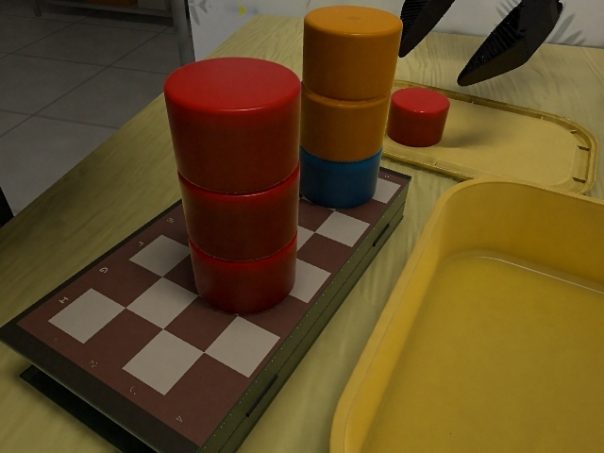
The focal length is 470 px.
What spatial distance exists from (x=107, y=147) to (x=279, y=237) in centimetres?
28.8

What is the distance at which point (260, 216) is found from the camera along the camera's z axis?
19.7 centimetres

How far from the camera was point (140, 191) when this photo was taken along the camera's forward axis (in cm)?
38.1

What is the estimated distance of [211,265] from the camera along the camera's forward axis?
216 millimetres

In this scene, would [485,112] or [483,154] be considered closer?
[483,154]

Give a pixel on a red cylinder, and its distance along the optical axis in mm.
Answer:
(257, 292), 225 mm

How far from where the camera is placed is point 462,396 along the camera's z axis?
0.245 metres

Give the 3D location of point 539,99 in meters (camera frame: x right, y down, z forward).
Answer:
(0.276, -0.148, 0.545)

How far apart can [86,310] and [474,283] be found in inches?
9.18

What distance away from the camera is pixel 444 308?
29.1 cm

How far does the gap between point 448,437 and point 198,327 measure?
0.435 ft

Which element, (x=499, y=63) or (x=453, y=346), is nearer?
(x=453, y=346)

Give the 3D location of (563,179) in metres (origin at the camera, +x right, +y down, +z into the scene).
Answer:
(0.225, -0.040, 0.402)

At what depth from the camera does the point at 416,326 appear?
0.912ft

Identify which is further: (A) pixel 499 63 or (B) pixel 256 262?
(A) pixel 499 63

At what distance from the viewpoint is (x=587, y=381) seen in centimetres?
25.4

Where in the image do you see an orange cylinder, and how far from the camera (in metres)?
(360, 136), 0.269 metres

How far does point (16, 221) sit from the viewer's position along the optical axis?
34.6 cm

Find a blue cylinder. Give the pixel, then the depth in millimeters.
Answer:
(324, 183), 293 millimeters

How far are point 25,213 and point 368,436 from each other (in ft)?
0.968
